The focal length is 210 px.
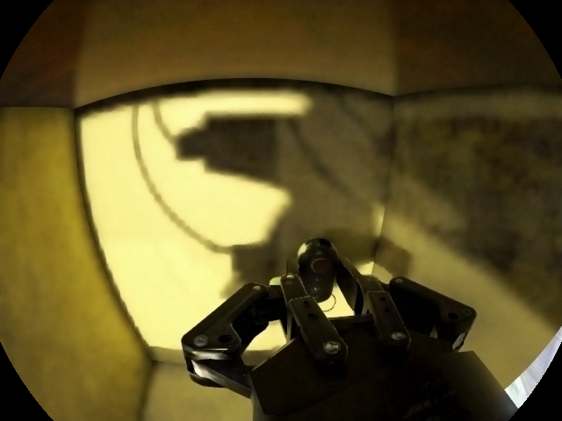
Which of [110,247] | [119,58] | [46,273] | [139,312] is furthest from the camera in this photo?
[139,312]

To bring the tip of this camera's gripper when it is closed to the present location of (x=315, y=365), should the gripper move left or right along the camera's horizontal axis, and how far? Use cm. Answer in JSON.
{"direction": "left", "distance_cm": 1.7}

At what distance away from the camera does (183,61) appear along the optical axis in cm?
8.5

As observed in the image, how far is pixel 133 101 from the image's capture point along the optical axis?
119mm

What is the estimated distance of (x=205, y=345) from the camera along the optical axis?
63 mm

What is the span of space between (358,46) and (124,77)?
0.417 feet

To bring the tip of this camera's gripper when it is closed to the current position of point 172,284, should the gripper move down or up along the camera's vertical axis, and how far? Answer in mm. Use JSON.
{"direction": "down", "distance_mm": 23}

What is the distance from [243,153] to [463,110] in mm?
149

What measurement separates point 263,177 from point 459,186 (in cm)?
13.3

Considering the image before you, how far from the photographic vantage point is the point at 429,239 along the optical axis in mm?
123

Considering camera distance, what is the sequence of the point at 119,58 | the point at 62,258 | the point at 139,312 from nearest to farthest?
the point at 119,58 → the point at 62,258 → the point at 139,312

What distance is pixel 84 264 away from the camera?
0.424 feet

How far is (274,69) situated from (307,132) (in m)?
0.053

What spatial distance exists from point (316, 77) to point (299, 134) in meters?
0.044

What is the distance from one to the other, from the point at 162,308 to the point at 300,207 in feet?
0.568

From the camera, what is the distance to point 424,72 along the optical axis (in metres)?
0.079

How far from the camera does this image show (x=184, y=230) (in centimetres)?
15.8

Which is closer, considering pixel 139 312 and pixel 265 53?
pixel 265 53

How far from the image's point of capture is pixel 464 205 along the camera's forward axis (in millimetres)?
92

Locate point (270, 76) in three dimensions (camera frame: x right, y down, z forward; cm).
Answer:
(-0.8, -9.3, 12.8)

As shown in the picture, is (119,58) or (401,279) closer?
(119,58)

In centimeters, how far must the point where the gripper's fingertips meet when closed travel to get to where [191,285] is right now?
11.3

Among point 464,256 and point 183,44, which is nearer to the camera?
point 183,44

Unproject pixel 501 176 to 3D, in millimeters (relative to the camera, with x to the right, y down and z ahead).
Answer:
(111, -17, 65)

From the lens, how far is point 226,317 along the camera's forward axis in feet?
0.272

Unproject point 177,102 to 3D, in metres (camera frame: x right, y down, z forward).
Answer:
(-0.073, -0.077, 0.126)

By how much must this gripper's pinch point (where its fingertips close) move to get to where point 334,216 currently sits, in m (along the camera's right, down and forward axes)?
(0.016, -0.041, 0.011)
